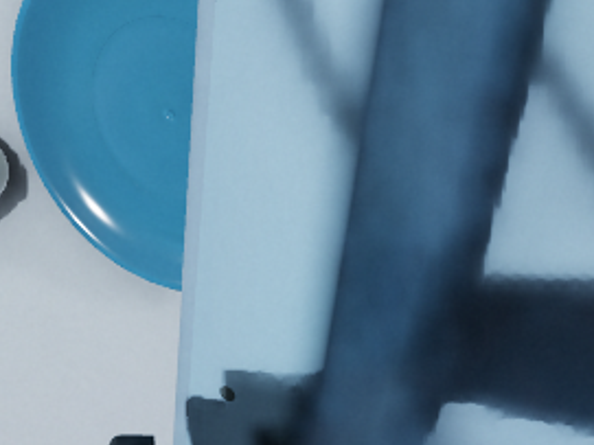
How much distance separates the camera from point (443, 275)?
7.6 in
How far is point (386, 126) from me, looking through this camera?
5.5 in
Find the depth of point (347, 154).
5.3 in
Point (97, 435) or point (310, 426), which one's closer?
point (310, 426)
